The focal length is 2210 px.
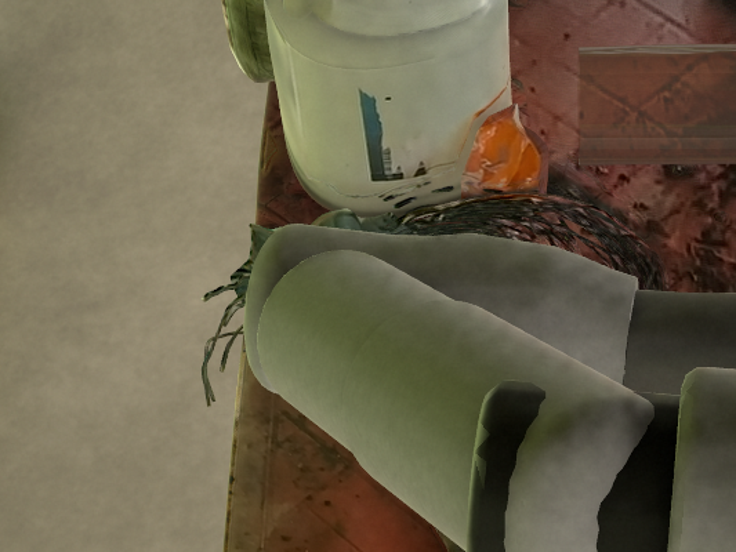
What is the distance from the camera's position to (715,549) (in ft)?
2.603

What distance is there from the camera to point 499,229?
4.884 ft

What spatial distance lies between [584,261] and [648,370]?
2.58 inches

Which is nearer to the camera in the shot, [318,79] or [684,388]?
[684,388]

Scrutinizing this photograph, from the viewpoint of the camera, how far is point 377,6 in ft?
4.792

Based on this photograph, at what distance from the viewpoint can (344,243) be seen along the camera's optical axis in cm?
110.1

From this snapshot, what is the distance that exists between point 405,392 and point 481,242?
7.97 inches

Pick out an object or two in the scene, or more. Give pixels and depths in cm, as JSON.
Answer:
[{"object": "clear plastic container", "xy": [662, 82], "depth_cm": 154.9}]

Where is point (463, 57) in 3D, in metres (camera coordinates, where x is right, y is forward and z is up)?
(0.064, 1.474, 0.146)

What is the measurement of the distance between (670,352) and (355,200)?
529 mm

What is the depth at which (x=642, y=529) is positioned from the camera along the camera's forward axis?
808mm

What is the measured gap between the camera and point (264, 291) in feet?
3.577

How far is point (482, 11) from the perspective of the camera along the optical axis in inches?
58.16

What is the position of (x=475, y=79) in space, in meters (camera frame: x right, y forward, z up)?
(0.073, 1.496, 0.134)

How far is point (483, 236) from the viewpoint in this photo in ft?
3.622

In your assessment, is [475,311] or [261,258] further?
[261,258]

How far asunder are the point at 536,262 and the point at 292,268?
0.121 meters

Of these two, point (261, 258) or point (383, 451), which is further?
point (261, 258)
